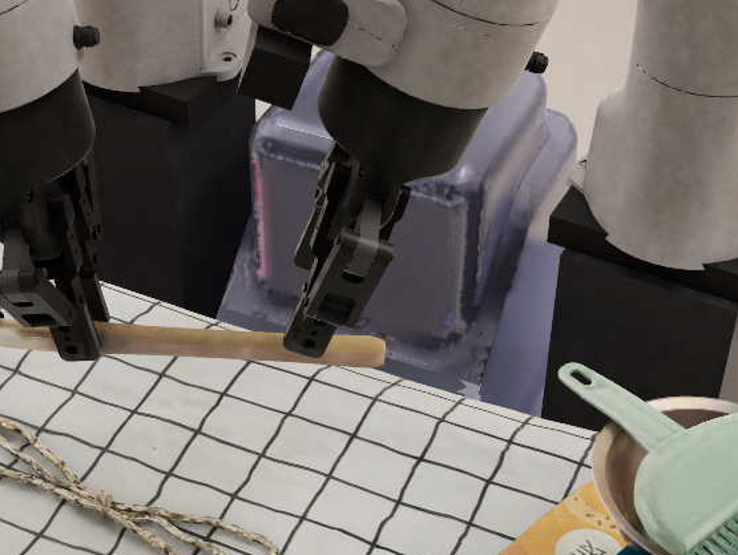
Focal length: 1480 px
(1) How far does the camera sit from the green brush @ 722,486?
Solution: About 29.5 inches.
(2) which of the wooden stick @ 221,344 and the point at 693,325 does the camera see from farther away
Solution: The point at 693,325 is deeper.
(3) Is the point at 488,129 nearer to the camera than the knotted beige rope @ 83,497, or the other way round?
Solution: Closer: the knotted beige rope @ 83,497
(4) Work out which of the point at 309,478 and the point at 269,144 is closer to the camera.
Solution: The point at 309,478, it seems.
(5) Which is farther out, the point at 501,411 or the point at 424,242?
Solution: It's the point at 424,242.
